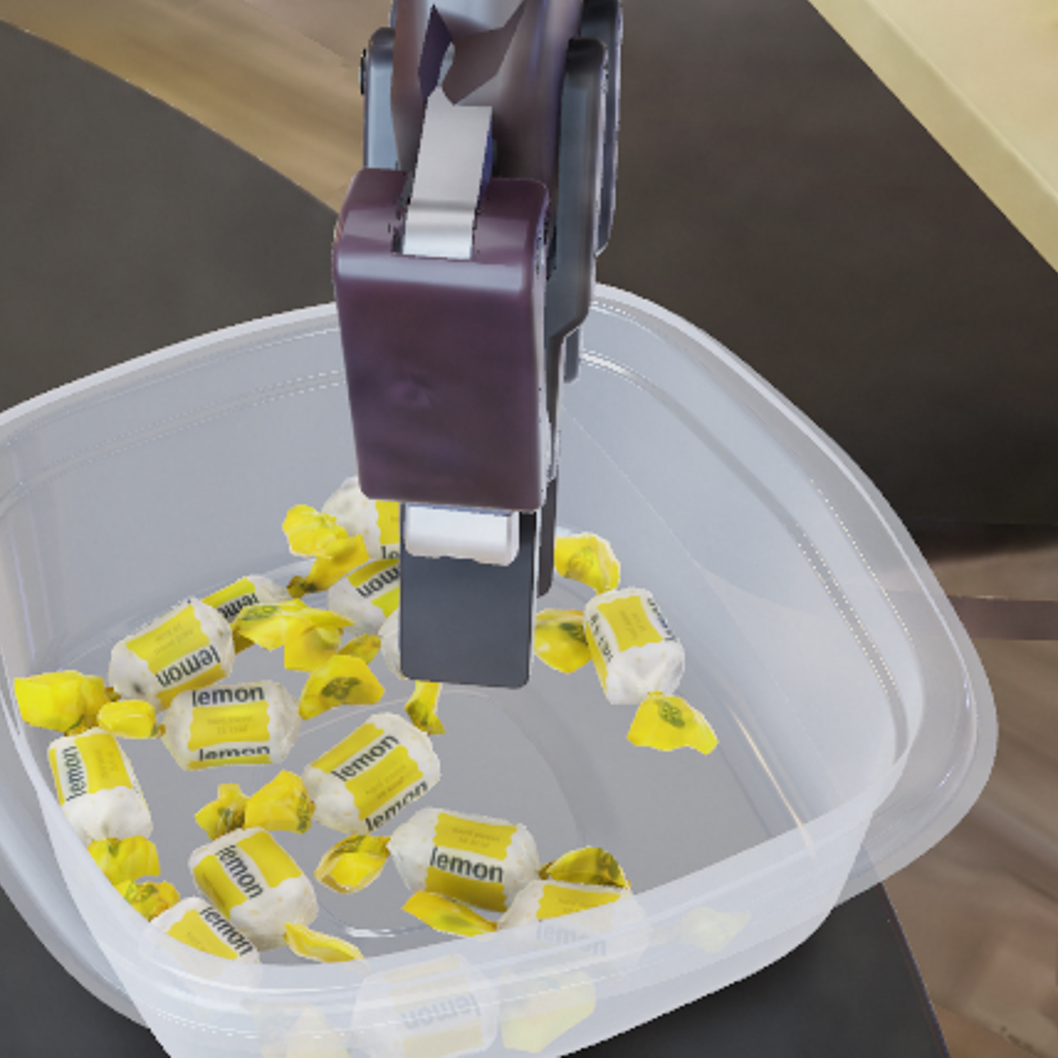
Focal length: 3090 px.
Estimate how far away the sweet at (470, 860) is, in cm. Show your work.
True size ≈ 5.3 cm
Edges: (336, 844), (630, 881)
Apparent size = √((630 − 336)² + (881 − 844)²) = 296 px
Depth = focal length × true size ÷ apparent size = 3090 × 5.3 ÷ 296 = 55.3 cm
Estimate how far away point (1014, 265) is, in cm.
112.8
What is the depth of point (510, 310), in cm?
41.3
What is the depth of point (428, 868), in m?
0.541
